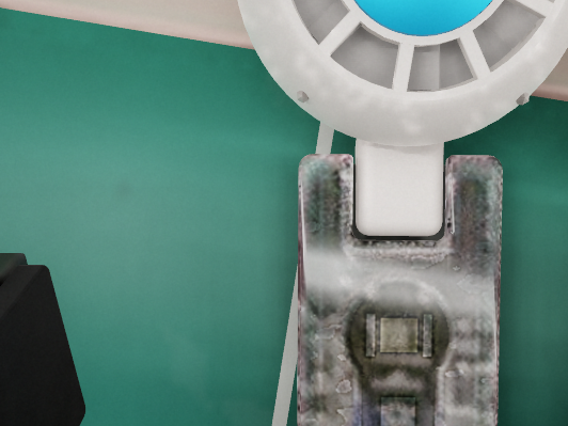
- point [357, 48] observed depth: 10.8 cm
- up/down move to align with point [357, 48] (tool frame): 2.5 cm up
